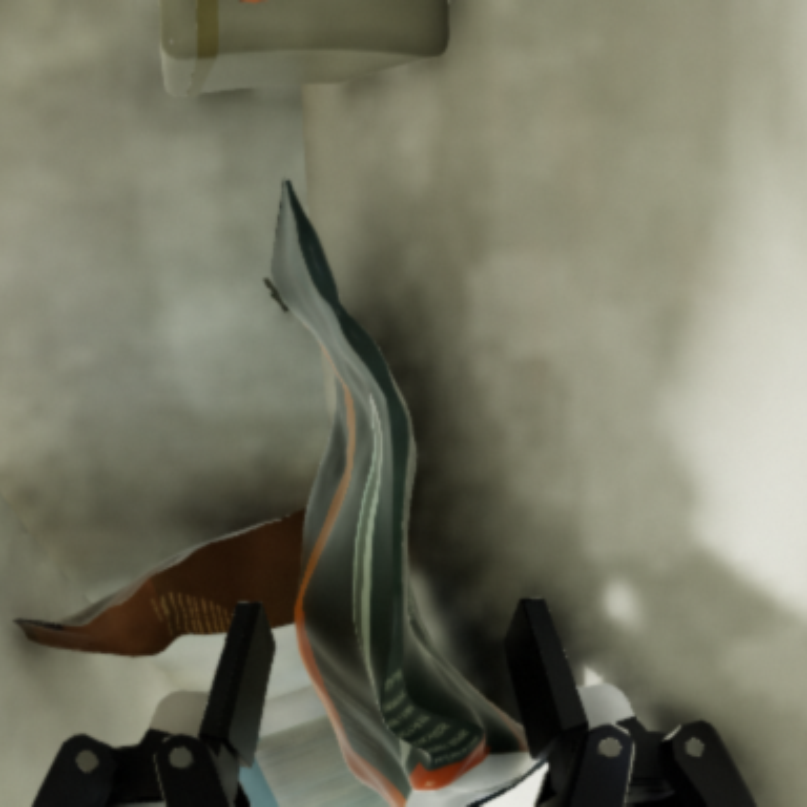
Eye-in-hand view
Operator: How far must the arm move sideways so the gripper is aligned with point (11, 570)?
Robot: left 8.4 in
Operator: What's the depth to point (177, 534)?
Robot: 10.4 in
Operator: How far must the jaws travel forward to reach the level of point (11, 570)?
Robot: 1.7 in
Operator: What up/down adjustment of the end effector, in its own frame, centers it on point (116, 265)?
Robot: up 3.1 in
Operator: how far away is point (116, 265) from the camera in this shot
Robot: 6.5 in
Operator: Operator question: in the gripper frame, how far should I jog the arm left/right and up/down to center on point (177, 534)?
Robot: left 5.5 in; down 4.0 in
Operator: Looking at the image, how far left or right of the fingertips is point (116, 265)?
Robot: left 4.8 in
